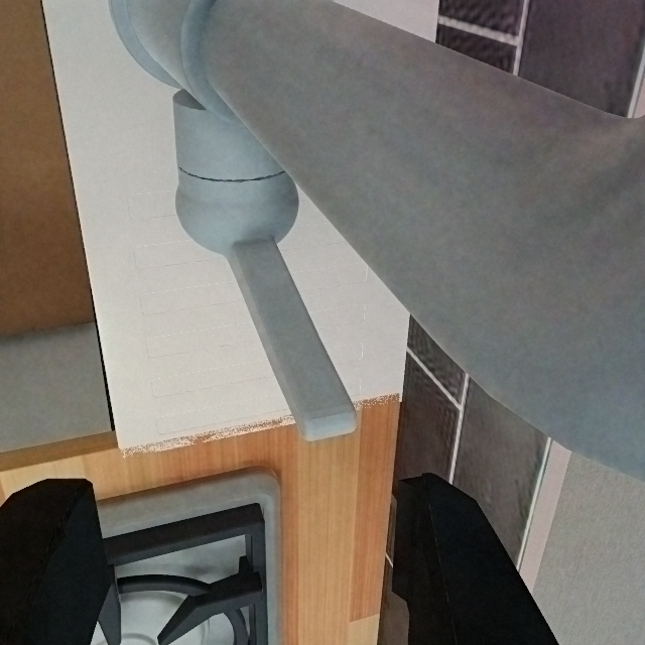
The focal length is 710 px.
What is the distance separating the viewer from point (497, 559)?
0.10 m

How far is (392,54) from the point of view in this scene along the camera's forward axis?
0.08m

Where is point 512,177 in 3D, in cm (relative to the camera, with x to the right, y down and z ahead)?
(1.4, -1.1, 5.4)

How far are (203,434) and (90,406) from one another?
0.05 meters

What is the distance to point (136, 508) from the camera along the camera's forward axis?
0.28 meters

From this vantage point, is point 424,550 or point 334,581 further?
point 334,581

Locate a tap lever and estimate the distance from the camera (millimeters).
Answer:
[308,378], 150 millimeters

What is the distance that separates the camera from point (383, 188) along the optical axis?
0.227 feet

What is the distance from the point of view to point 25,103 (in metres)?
0.30

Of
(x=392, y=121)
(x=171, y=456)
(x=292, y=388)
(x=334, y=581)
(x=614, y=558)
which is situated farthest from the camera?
(x=614, y=558)

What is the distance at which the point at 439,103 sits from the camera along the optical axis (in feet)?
0.22

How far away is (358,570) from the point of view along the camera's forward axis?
1.197 ft

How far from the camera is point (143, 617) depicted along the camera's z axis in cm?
30.2

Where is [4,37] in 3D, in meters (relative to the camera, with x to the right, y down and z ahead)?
(-0.128, -0.114, 0.286)

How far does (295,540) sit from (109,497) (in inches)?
3.72

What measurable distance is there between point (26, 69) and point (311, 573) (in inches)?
10.38

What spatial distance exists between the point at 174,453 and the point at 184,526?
3.0 centimetres

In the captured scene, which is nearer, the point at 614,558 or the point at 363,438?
the point at 363,438
